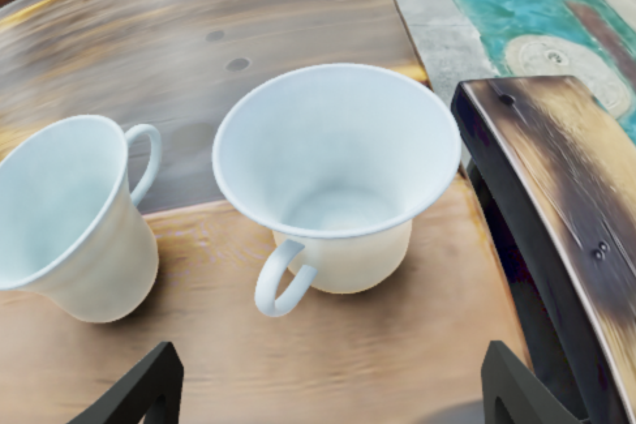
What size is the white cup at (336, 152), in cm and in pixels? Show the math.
Physical size ≈ 9.6 cm
Edge pixels: (309, 66), (378, 283)
Size in the image = √((378 - 309)² + (283 - 66)²) = 228 px
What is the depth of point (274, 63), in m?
0.287
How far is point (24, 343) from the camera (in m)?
0.188
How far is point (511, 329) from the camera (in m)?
0.189
